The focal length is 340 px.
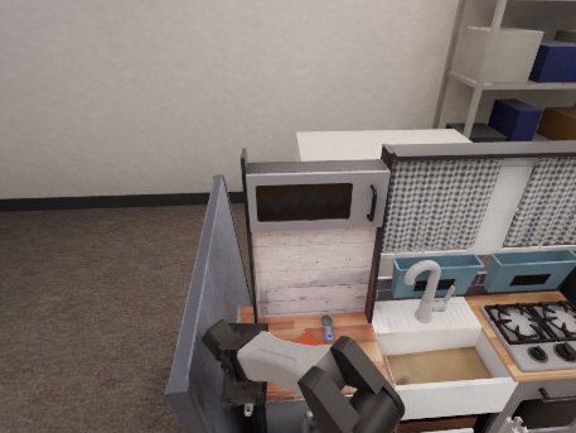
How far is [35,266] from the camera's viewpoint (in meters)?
2.095

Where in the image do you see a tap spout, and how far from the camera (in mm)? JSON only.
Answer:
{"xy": [410, 278], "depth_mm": 919}

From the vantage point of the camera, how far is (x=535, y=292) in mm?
1117

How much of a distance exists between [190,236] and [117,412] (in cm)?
112.7

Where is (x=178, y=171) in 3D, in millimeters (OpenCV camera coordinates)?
(-788, -336, 2506)

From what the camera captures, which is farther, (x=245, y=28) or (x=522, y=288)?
(x=245, y=28)

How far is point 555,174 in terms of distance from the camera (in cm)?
85.5

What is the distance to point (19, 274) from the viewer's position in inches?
80.43

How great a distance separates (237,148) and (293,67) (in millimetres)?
666

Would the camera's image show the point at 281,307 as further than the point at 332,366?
Yes

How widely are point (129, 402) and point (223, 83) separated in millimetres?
1774

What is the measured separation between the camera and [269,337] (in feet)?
1.871

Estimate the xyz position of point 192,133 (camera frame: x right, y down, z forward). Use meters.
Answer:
(-0.650, -0.576, 2.355)

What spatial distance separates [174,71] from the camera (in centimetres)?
213.4

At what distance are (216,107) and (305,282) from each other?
1.656 m

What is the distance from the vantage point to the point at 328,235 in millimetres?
898

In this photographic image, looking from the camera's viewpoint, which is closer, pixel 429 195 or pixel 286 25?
pixel 429 195

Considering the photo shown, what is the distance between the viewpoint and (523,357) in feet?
2.982

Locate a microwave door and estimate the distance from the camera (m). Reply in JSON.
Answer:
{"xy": [325, 192], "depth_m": 0.789}
